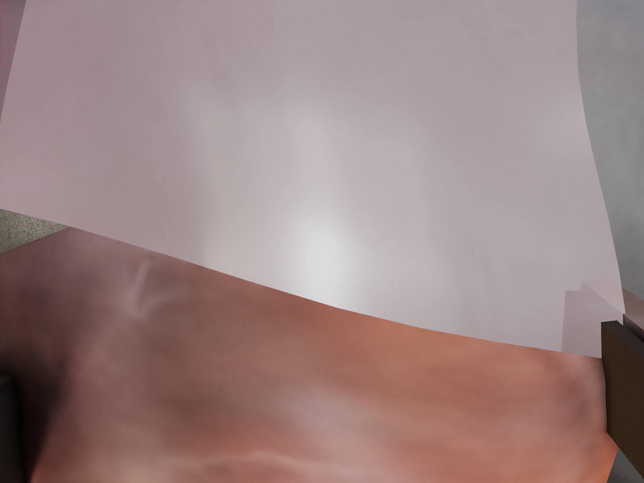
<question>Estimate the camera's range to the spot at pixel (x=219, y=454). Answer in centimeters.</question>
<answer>~5.7 centimeters</answer>
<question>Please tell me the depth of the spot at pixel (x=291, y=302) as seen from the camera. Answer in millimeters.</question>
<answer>~60 millimeters</answer>
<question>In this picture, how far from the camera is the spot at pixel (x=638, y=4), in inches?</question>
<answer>~11.3 inches</answer>
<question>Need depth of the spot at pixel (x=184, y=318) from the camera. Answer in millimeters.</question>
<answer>~57 millimeters</answer>
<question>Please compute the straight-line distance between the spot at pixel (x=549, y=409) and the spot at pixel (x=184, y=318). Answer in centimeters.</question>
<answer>~4.1 centimeters</answer>
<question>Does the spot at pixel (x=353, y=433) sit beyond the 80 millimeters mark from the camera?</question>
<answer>no</answer>
